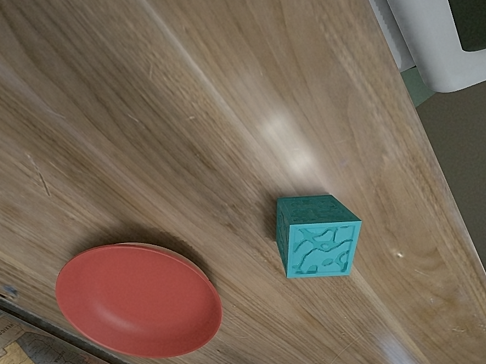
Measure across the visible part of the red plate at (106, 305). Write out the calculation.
Real size ≈ 17.0 cm
Edge pixels: (55, 287), (222, 311)
Size in pixels = √((222 − 55)² + (311 − 287)²) = 169 px
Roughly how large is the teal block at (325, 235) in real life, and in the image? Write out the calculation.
Real size ≈ 7.3 cm
Edge pixels: (276, 237), (358, 234)
Size in pixels = √((358 − 276)² + (237 − 234)²) = 82 px
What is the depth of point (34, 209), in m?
0.192
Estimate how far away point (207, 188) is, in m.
0.182
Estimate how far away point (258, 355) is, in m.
0.294
